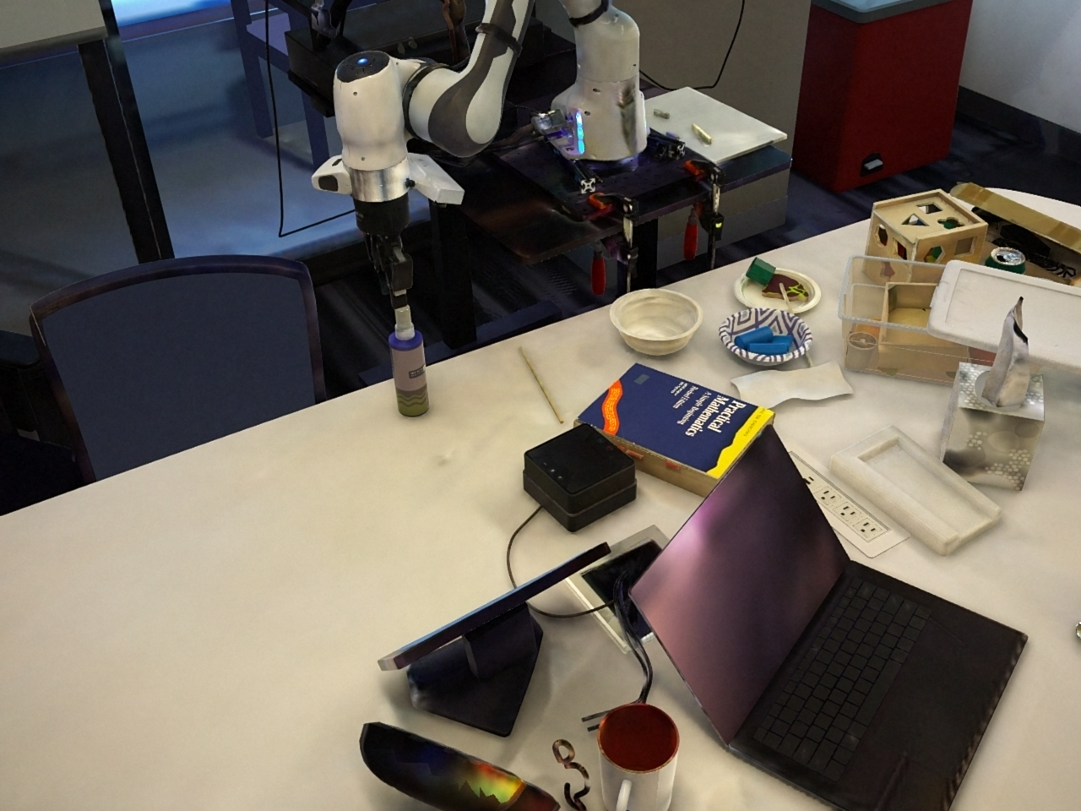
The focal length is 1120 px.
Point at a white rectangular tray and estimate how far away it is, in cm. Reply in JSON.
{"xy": [911, 473], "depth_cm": 158.7}
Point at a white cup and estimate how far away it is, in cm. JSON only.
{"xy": [640, 740], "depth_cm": 121.6}
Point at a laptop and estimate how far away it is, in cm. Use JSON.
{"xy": [741, 623], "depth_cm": 130.6}
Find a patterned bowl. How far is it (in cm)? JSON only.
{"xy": [779, 321], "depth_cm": 188.2}
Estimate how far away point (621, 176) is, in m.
2.026
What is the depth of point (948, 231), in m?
1.870
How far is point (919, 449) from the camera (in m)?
1.610
